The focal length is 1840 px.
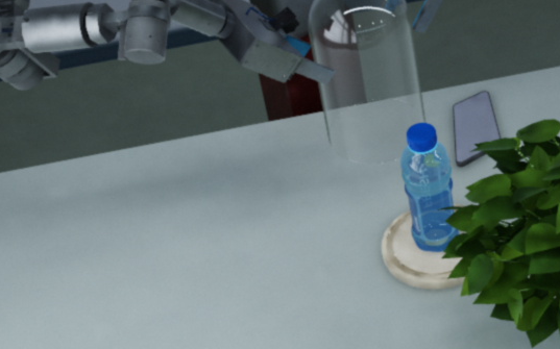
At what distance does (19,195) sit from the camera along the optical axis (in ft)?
9.658

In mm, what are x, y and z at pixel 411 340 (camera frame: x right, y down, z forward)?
(184, 232, 2586)

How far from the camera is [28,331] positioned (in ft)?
8.911

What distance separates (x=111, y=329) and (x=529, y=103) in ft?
2.483

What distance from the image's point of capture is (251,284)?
106.88 inches

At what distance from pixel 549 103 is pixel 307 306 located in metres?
0.545

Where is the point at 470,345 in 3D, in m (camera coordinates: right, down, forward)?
(0.265, 0.237, 2.562)

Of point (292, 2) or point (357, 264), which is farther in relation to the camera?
point (292, 2)

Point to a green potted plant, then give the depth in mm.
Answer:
[550,229], 2323 mm

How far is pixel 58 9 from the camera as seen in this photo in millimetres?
2428

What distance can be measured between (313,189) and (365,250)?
0.165m

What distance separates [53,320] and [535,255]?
793 mm

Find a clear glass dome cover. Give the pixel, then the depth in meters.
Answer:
(376,95), 2.597 meters

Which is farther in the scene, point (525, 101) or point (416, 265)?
point (525, 101)

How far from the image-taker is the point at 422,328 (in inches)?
102.30

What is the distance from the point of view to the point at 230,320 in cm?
266.9

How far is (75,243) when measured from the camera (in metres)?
2.841

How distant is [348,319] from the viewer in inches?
103.69

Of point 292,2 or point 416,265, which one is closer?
point 416,265
